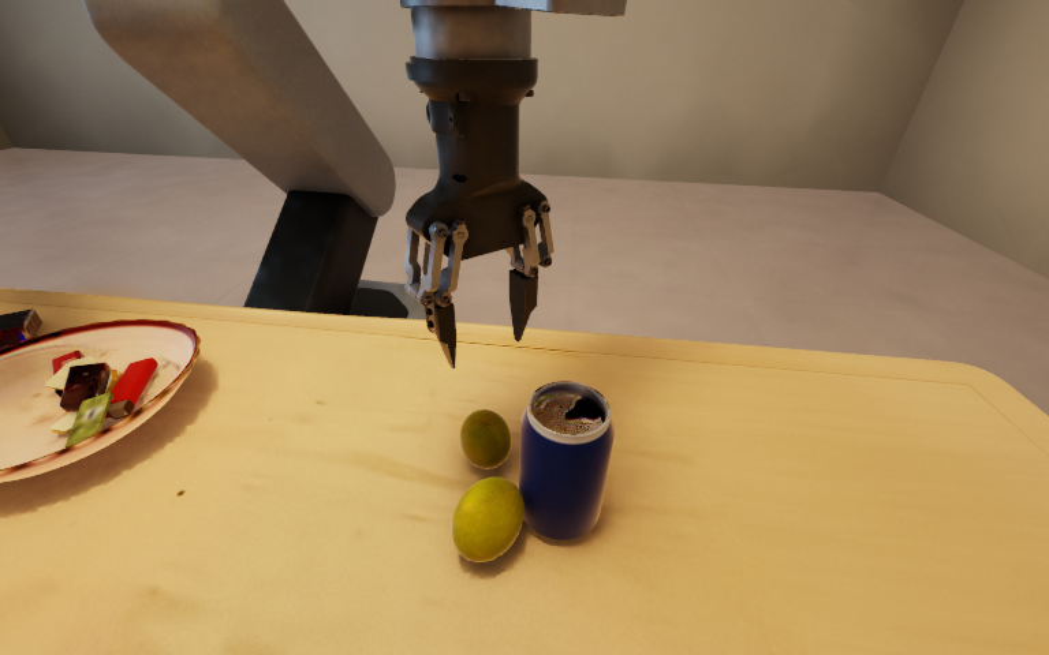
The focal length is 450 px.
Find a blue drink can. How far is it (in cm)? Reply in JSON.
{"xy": [559, 508], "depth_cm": 32.1}
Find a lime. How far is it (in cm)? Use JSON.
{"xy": [488, 501], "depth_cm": 31.7}
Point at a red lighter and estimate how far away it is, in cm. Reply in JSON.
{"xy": [118, 408], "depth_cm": 41.6}
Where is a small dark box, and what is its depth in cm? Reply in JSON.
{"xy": [90, 386], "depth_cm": 43.0}
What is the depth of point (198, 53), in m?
0.522
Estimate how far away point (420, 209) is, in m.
0.264
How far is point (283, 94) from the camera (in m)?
0.603
